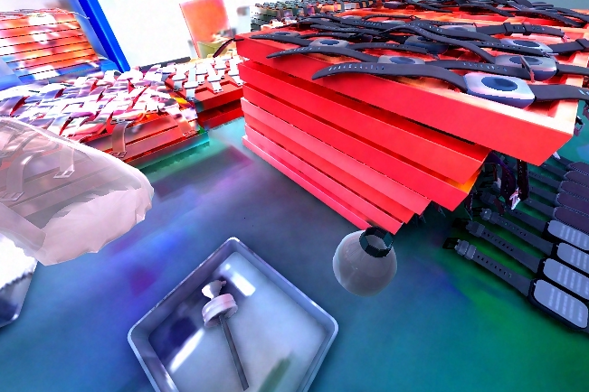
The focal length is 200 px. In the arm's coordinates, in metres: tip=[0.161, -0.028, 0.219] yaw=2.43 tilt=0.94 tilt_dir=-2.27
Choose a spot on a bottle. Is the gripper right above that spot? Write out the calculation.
Bottle: pixel (362, 260)
Going straight down, the gripper lands at: (268, 370)
Offset right in the picture ≈ 0.099 m
Offset up in the picture ≈ 0.081 m
Picture right, in the arm's axes = (cos(yaw), sin(yaw)) = (cos(2.43), sin(2.43)) = (-0.757, 0.653)
Picture up, in the arm's axes = (-sin(yaw), cos(yaw)) = (-0.653, -0.757)
Move = offset right · picture right + offset up · picture up = 0.099 · (-0.757, 0.653) + 0.081 · (-0.653, -0.757) = (-0.128, 0.003) m
Target = tip + move = (0.161, -0.028) + (-0.128, 0.003) = (0.033, -0.025) m
Distance to move = √((-0.128)² + 0.003²) = 0.128 m
Lined up (within 0.02 m)? 0.128 ≥ 0.02, so no
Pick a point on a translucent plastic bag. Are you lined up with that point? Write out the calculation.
Translucent plastic bag: pixel (21, 181)
Going straight down, the gripper lands at: (268, 370)
Offset right in the picture ≈ -0.263 m
Offset up in the picture ≈ 0.148 m
Picture right, in the arm's axes = (cos(yaw), sin(yaw)) = (cos(2.43), sin(2.43)) = (-0.757, 0.653)
Picture up, in the arm's axes = (-sin(yaw), cos(yaw)) = (-0.653, -0.757)
Move = offset right · picture right + offset up · picture up = -0.263 · (-0.757, 0.653) + 0.148 · (-0.653, -0.757) = (0.102, -0.284) m
Target = tip + move = (0.161, -0.028) + (0.102, -0.284) = (0.263, -0.312) m
Distance to move = √(0.102² + (-0.284)²) = 0.302 m
Lined up (within 0.02 m)? 0.302 ≥ 0.02, so no
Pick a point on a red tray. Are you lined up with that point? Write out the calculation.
Red tray: pixel (370, 210)
Going straight down, the gripper lands at: (268, 370)
Offset right in the picture ≈ 0.140 m
Offset up in the picture ≈ 0.163 m
Picture right, in the arm's axes = (cos(yaw), sin(yaw)) = (cos(2.43), sin(2.43)) = (-0.757, 0.653)
Picture up, in the arm's axes = (-sin(yaw), cos(yaw)) = (-0.653, -0.757)
Move = offset right · picture right + offset up · picture up = 0.140 · (-0.757, 0.653) + 0.163 · (-0.653, -0.757) = (-0.212, -0.032) m
Target = tip + move = (0.161, -0.028) + (-0.212, -0.032) = (-0.051, -0.060) m
Distance to move = √((-0.212)² + (-0.032)²) = 0.214 m
Lined up (within 0.02 m)? 0.214 ≥ 0.02, so no
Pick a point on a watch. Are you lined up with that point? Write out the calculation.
Watch: pixel (571, 286)
Going straight down, the gripper lands at: (268, 370)
Offset right in the picture ≈ 0.345 m
Offset up in the picture ≈ 0.069 m
Picture right, in the arm's axes = (cos(yaw), sin(yaw)) = (cos(2.43), sin(2.43)) = (-0.757, 0.653)
Picture up, in the arm's axes = (-sin(yaw), cos(yaw)) = (-0.653, -0.757)
Move = offset right · picture right + offset up · picture up = 0.345 · (-0.757, 0.653) + 0.069 · (-0.653, -0.757) = (-0.306, 0.173) m
Target = tip + move = (0.161, -0.028) + (-0.306, 0.173) = (-0.145, 0.145) m
Distance to move = √((-0.306)² + 0.173²) = 0.352 m
Lined up (within 0.02 m)? 0.352 ≥ 0.02, so no
